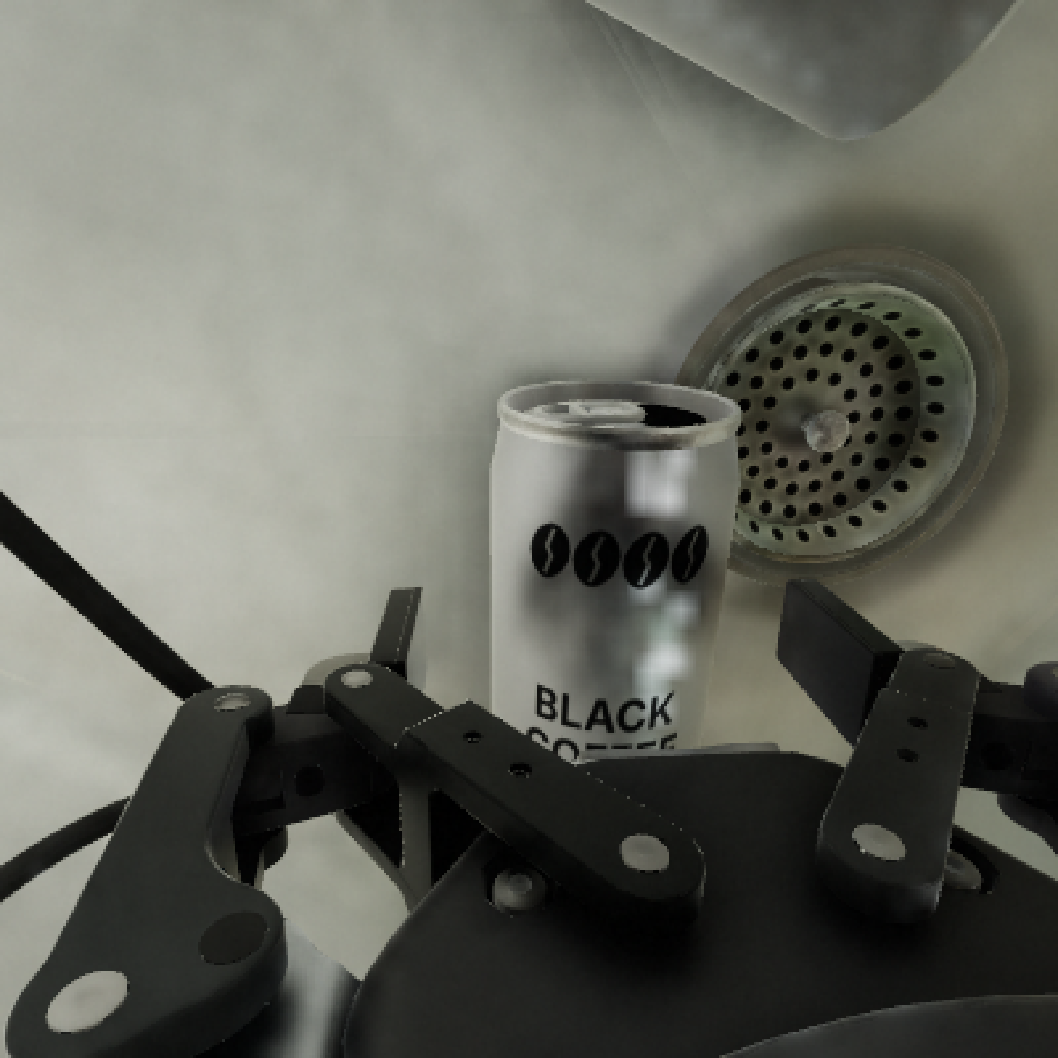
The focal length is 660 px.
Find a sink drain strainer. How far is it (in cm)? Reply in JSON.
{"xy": [831, 355], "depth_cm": 19.5}
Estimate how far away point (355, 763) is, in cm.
10.5
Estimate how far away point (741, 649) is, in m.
0.213
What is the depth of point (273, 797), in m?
0.101
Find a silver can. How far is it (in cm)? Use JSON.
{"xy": [591, 519], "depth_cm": 13.0}
